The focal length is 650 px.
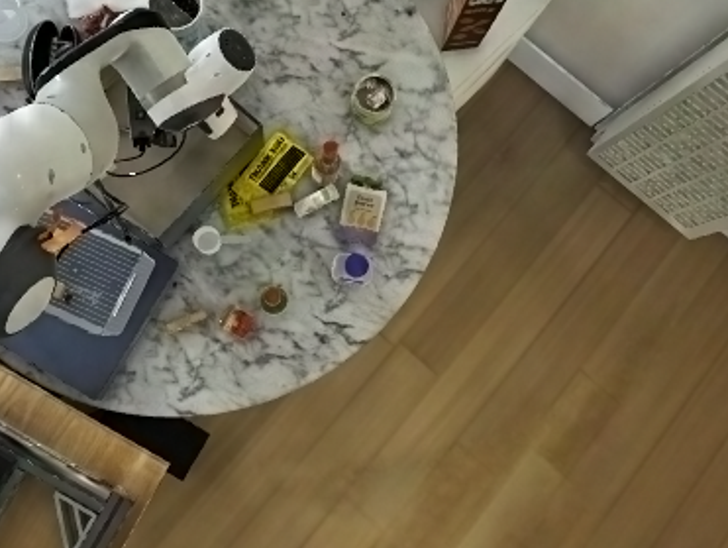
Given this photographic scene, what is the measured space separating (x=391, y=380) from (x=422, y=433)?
0.172 m

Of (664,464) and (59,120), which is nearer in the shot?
(59,120)

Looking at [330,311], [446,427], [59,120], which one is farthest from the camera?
[446,427]

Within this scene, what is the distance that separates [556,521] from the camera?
1.971 meters

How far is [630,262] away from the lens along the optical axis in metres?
2.088

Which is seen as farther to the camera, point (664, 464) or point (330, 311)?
point (664, 464)

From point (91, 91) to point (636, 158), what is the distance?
1531 mm

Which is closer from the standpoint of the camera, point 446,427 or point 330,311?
point 330,311

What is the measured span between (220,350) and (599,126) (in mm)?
1491

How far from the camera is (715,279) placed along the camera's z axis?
83.28 inches

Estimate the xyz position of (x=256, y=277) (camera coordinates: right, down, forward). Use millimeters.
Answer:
(-200, 5, 1198)

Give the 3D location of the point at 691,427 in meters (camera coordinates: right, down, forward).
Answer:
(0.960, 0.440, 2.052)

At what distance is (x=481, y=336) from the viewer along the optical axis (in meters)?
2.004

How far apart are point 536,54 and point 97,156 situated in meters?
1.631

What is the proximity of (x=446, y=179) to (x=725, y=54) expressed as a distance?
0.684 metres

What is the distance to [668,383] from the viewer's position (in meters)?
2.058

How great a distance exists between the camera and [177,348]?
1167mm

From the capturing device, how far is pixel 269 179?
1.217m

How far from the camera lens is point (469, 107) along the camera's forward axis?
2.083 metres

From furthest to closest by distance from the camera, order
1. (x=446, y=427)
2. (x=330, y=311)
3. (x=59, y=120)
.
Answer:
(x=446, y=427) > (x=330, y=311) > (x=59, y=120)

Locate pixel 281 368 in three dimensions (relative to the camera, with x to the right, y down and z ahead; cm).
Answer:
(-14.9, 16.5, 118.7)

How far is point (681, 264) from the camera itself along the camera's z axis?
82.99 inches

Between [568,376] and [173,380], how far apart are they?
1.278 meters
